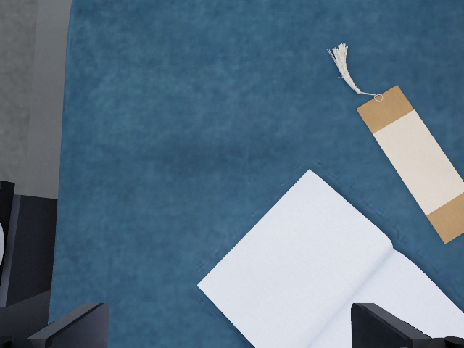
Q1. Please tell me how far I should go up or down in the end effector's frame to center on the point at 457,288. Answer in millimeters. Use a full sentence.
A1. The TCP, moving up or down in the end effector's frame to center on the point at 457,288, needs to go 51 millimeters down.

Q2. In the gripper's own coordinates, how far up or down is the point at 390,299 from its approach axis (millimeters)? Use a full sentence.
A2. The up/down offset of the point at 390,299 from the tool axis, in the end effector's frame, is 63 millimeters down.

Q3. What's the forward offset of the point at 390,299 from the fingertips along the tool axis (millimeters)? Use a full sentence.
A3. Along the gripper's pointing direction, the point at 390,299 lies ahead of the fingertips by 292 millimeters.

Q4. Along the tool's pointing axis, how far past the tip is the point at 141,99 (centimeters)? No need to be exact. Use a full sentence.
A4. Looking down the gripper's axis, the fingertips are behind the point at 141,99 by 30 centimeters.

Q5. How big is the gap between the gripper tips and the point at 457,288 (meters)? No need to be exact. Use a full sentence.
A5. The distance separating the point at 457,288 from the fingertips is 0.42 meters.

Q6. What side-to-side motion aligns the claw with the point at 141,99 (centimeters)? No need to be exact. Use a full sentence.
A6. Measured left/right from the fingertips, the point at 141,99 sits 12 centimeters to the left.

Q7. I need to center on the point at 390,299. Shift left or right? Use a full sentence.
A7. In this image, the point at 390,299 sits on the gripper's right.

